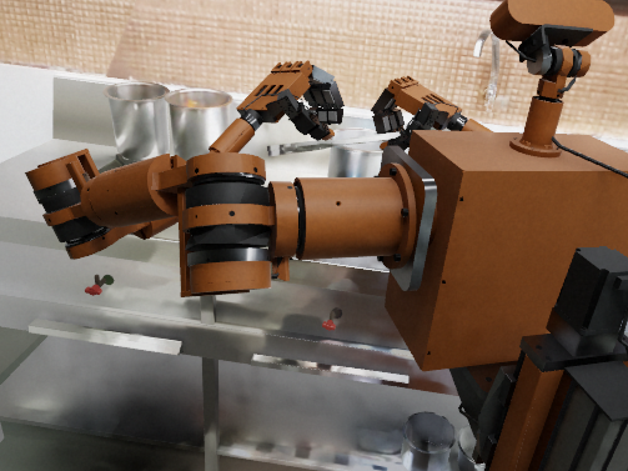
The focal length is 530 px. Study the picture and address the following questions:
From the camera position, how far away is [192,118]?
5.536 feet

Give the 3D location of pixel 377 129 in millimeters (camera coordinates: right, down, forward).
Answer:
(149, -248, 1235)

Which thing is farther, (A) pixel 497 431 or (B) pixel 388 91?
(B) pixel 388 91

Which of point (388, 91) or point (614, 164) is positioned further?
point (388, 91)

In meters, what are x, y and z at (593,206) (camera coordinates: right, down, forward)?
(0.358, -0.037, 0.656)

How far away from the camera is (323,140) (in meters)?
1.224

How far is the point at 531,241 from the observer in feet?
2.166

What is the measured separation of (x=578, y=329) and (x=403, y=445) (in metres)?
1.235

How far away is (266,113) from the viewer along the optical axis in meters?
1.100

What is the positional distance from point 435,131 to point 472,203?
15.8 cm

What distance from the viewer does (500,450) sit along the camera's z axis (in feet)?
2.220

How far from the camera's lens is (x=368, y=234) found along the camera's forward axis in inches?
25.15

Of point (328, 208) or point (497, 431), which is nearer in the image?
point (328, 208)

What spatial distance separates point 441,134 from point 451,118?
481mm

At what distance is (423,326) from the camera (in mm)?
712

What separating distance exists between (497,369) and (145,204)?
52.7 centimetres

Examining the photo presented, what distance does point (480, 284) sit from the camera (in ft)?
2.212
